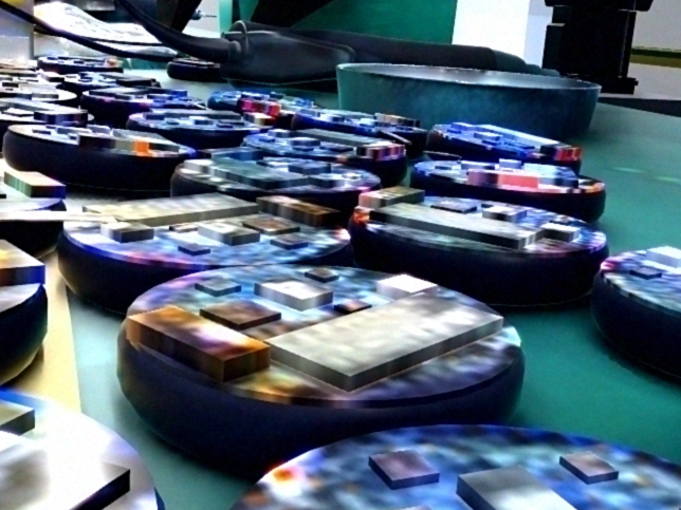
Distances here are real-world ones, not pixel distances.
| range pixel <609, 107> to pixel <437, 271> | 46.5cm |
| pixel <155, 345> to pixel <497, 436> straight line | 3.5cm |
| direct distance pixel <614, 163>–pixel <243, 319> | 24.6cm |
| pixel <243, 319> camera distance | 9.6cm |
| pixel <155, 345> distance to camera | 8.8cm |
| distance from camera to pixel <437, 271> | 13.7cm |
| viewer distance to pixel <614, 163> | 31.3cm |
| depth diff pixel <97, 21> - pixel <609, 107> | 14.2cm |
